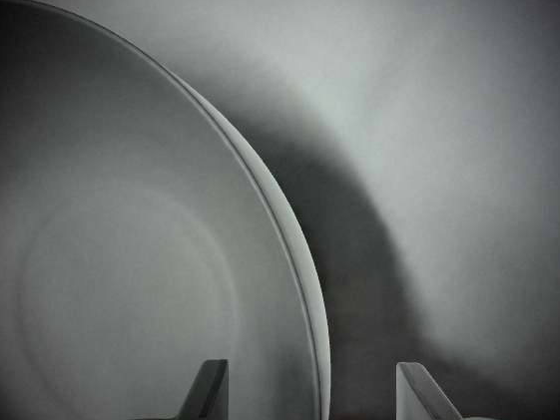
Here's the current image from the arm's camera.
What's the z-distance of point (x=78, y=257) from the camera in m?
0.190 m
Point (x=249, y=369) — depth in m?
0.171 m
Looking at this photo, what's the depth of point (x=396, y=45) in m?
0.157 m
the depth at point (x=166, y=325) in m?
0.180 m
